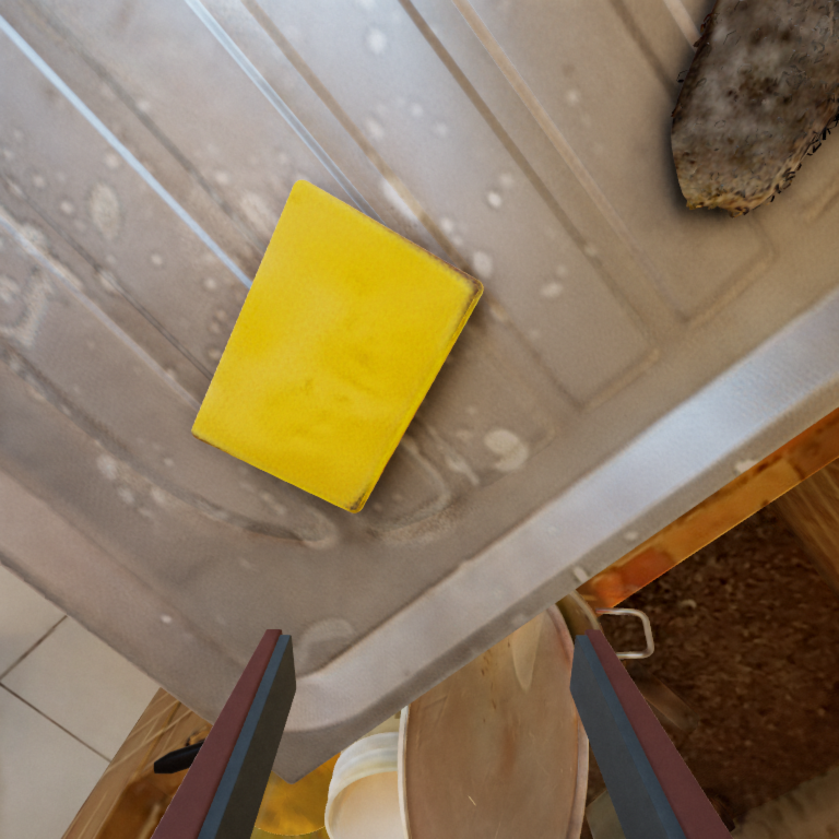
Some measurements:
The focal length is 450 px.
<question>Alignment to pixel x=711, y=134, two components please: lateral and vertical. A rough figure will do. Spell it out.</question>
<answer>right nine centimetres; up fifteen centimetres</answer>
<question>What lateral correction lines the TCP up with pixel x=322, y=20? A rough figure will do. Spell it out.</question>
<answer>left four centimetres</answer>
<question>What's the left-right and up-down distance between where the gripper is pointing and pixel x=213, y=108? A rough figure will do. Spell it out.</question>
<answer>left eight centimetres; up sixteen centimetres</answer>
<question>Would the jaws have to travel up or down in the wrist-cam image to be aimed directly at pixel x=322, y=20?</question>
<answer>up</answer>
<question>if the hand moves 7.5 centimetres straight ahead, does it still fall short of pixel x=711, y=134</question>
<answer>no</answer>
